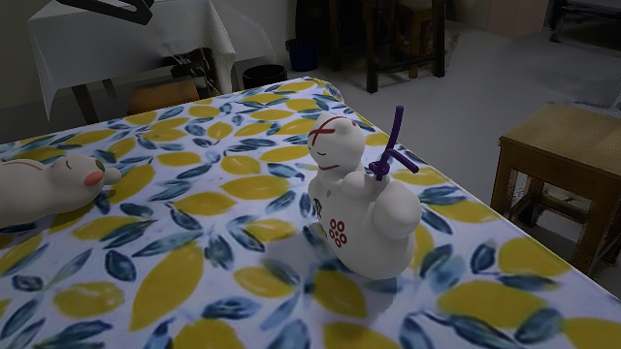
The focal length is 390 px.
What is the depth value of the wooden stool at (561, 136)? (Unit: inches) 40.5
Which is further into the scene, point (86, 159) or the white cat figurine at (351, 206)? point (86, 159)
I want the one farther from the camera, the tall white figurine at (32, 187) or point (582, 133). point (582, 133)
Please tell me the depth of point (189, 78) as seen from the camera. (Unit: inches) 65.7
